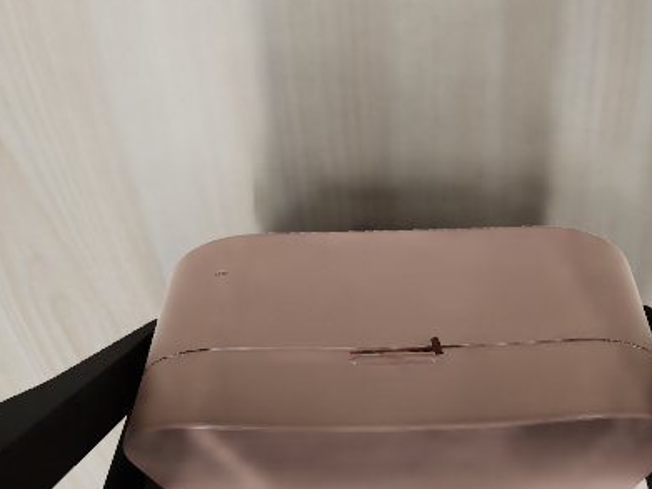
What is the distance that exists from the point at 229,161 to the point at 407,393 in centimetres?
7.3

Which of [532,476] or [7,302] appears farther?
[7,302]

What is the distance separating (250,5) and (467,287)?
6.5 cm

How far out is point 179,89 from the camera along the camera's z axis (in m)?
0.125

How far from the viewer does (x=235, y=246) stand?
9.9cm

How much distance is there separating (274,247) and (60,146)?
0.069m

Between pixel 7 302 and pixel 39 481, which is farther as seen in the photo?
pixel 7 302

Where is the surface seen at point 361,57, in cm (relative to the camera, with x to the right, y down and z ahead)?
(0.6, -3.5, 11.7)

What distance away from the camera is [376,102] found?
123 mm

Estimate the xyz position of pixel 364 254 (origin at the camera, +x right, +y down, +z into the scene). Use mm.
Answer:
(6, 1, 95)

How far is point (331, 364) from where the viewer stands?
0.084 m

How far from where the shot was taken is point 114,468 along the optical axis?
0.104 meters

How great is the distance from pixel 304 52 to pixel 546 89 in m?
0.048

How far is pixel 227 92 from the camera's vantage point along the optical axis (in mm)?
125

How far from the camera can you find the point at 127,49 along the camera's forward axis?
120 millimetres

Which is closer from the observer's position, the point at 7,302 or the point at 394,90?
the point at 394,90

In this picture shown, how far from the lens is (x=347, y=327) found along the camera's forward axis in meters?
0.088

